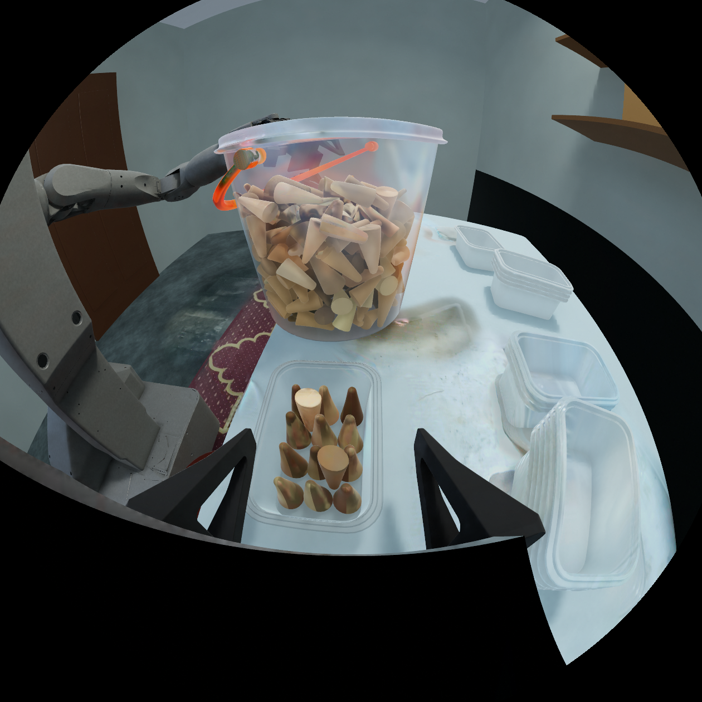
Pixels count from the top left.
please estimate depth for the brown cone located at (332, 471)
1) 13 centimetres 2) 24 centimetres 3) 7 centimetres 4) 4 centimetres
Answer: 1
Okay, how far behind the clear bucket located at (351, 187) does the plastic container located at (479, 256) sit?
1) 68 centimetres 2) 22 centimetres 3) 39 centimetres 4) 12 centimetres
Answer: 2
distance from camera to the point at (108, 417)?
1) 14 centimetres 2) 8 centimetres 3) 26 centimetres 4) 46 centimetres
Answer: 4
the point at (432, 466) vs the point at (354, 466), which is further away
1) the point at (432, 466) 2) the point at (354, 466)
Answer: 2
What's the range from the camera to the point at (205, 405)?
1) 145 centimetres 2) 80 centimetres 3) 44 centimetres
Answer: 2
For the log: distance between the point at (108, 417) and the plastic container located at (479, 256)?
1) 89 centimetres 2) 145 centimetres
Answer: 1
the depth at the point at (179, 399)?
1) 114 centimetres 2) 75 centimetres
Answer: 2
